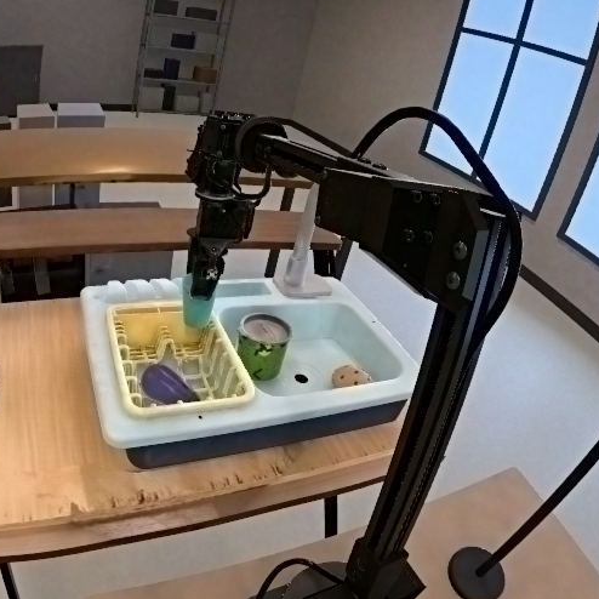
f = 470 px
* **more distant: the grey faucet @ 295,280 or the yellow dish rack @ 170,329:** the grey faucet
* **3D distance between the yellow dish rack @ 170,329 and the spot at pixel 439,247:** 41.3 centimetres
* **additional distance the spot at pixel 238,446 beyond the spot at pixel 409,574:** 18.6 centimetres
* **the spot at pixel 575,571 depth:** 46.8 centimetres
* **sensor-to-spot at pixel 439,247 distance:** 20.2 centimetres
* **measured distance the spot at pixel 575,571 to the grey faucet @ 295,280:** 56.1 centimetres
